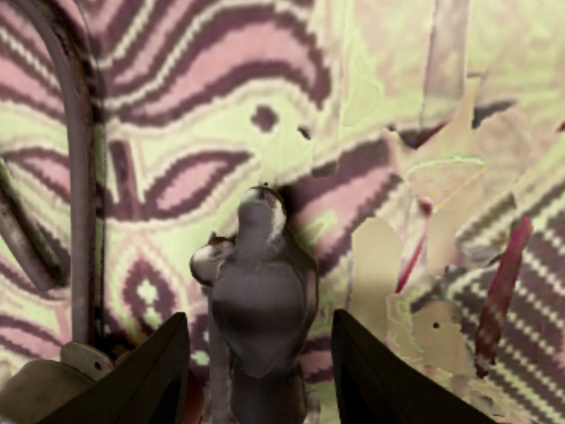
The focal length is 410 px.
> Is the spot at <543, 124> out past 0.2 meters from the camera? True or false?
false
> Is the spot at <56, 160> out past 0.25 meters from the camera? True or false?
false
> Is the spot at <186, 13> out past 0.3 meters from the camera? True or false?
false
